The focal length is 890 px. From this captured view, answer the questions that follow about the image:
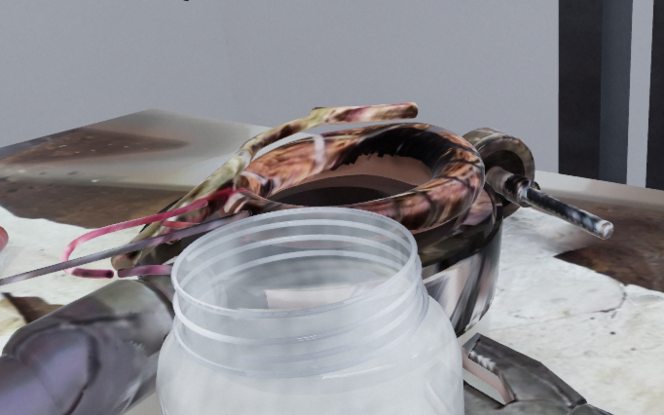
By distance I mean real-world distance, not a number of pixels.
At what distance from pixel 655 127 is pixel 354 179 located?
0.588m

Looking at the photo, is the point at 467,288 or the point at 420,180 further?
the point at 420,180

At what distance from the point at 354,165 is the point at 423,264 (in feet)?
0.274

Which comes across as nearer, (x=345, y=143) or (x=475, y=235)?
(x=475, y=235)

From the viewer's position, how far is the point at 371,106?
388mm

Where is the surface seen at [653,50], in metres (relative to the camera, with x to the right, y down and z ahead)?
(0.305, -0.149, 0.870)

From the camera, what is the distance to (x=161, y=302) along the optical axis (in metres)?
0.292

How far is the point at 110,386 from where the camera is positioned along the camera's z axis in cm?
27.1

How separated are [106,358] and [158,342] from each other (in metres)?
0.020

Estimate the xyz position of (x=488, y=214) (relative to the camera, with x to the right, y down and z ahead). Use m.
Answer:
(0.060, 0.003, 0.346)

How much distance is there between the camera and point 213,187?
0.343m

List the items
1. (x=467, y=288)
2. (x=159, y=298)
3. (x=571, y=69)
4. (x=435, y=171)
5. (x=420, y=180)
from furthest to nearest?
(x=571, y=69)
(x=420, y=180)
(x=435, y=171)
(x=467, y=288)
(x=159, y=298)

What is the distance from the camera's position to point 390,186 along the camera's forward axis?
0.385 m

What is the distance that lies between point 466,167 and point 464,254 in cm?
3.5

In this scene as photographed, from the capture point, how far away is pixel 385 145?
0.377 meters

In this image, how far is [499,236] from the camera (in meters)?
0.343

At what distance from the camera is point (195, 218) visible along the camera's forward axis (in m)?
0.324

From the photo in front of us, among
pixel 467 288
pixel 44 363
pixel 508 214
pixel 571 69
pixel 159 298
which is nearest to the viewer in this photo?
pixel 44 363

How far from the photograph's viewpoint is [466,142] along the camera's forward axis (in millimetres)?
357

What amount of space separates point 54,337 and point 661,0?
2.418ft

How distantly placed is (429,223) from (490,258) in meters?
0.029

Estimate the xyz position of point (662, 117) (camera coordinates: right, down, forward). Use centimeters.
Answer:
(32.1, -8.7, 88.7)

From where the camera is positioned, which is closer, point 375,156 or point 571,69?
point 375,156
